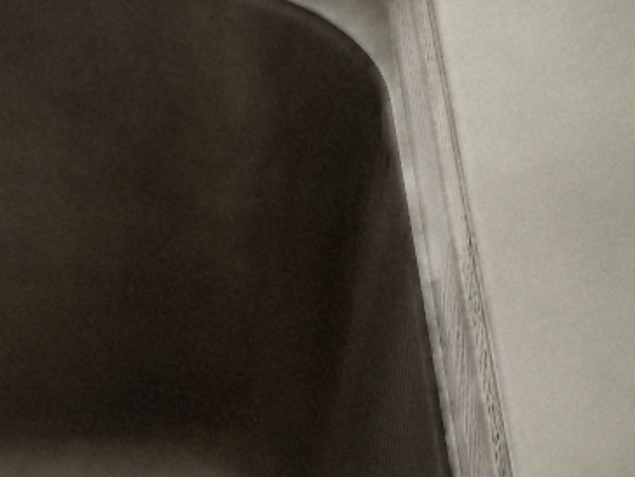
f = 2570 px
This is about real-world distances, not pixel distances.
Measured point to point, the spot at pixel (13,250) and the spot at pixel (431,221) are 196 mm apart.
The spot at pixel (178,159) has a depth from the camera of 810 mm.
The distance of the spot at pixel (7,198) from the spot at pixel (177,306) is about 68 mm.
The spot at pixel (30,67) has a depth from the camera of 789 mm.
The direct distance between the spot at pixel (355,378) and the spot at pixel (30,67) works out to 140 mm.
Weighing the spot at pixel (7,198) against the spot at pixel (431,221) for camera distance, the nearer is the spot at pixel (431,221).
